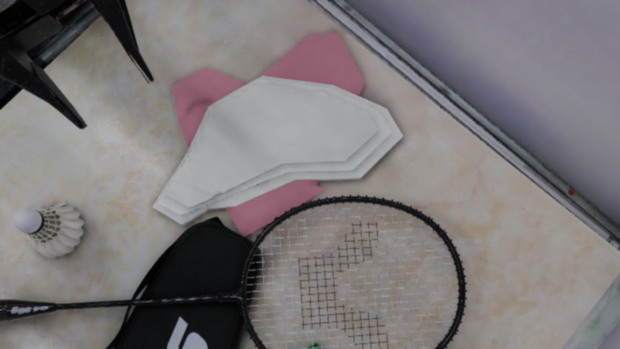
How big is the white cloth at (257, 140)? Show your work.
Physical span ≈ 25.9 cm
Edges: (180, 161), (384, 108)
Span in pixels = √((384 − 180)² + (161 − 108)²) = 211 px
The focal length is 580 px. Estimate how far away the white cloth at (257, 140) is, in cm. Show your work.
Distance = focal length × physical span / span in pixels = 580 × 25.9 / 211 = 71.2 cm
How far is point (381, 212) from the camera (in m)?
0.698
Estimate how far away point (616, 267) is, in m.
0.677
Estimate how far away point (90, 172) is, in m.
0.719
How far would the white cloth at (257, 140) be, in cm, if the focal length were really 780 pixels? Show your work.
Distance = focal length × physical span / span in pixels = 780 × 25.9 / 211 = 95.7 cm
